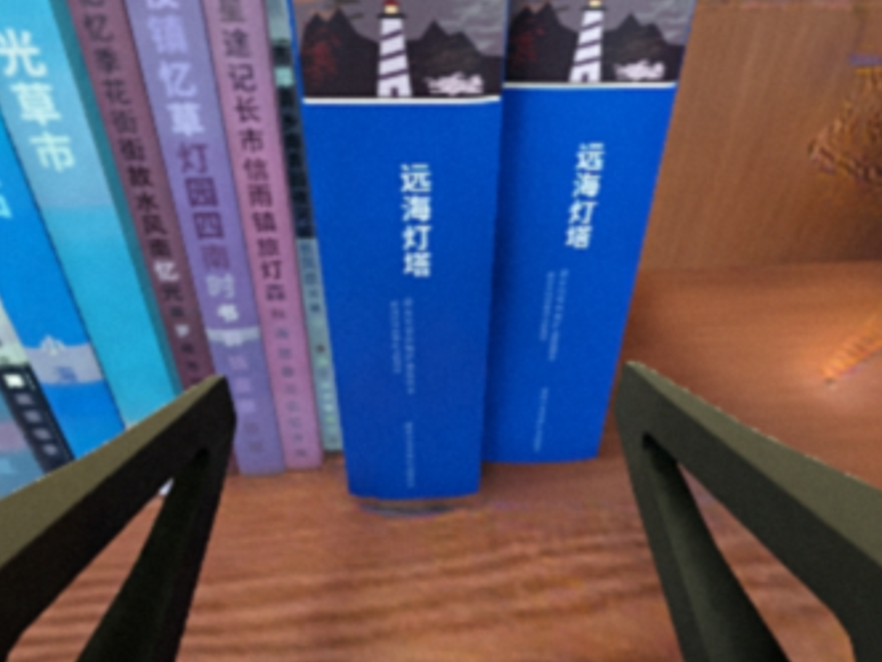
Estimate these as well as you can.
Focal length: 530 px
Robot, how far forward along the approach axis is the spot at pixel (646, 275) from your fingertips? ~20.3 centimeters
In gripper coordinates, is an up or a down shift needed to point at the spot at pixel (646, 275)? down
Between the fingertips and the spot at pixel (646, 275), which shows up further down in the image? the fingertips
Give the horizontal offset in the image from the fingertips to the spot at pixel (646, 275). 14.3 centimeters right
